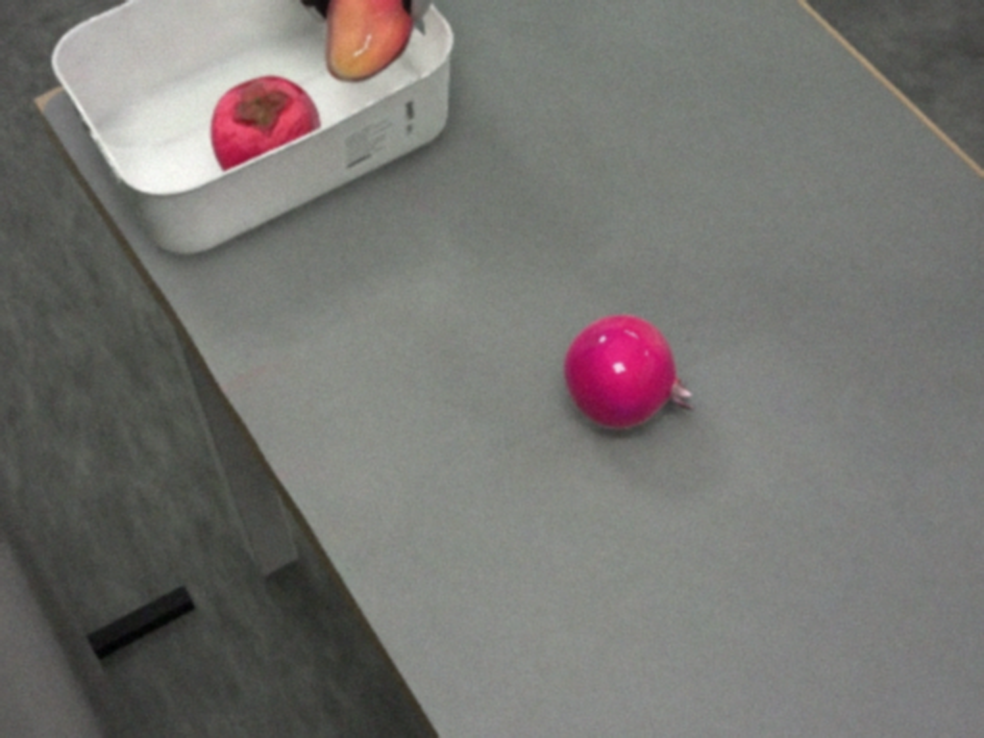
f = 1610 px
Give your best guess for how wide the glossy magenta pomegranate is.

Just about 3.0 inches.

